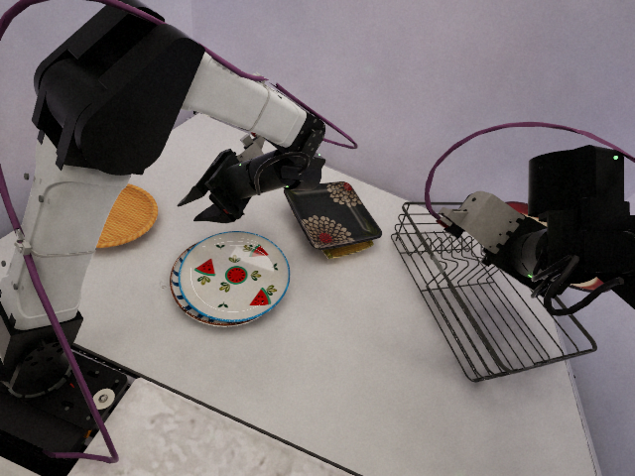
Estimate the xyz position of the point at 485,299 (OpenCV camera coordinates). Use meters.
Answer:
(0.401, 0.148, 0.751)

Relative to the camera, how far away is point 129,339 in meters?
0.492

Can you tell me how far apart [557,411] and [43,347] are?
0.822 meters

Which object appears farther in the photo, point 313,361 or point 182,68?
point 313,361

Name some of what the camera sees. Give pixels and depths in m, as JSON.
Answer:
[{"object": "black square plate", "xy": [342, 218], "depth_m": 0.763}, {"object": "white plate", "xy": [238, 267], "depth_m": 0.611}, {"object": "black wire dish rack", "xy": [486, 342], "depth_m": 0.526}]

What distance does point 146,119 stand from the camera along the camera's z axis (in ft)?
0.818

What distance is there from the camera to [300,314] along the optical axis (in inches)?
23.52

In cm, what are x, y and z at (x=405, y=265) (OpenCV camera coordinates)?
(21.2, 6.6, 76.0)

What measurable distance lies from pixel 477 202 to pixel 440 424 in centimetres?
37.6

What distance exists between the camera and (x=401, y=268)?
0.750 meters

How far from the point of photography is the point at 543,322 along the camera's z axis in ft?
2.457

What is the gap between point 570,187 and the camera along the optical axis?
29.6 centimetres

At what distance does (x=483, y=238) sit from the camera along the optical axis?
411mm

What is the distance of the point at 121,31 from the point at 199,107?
0.083 metres

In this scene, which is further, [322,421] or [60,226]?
[322,421]

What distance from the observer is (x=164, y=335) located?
509 millimetres

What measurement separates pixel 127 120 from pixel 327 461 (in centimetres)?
49.8

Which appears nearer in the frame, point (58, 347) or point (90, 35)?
point (90, 35)
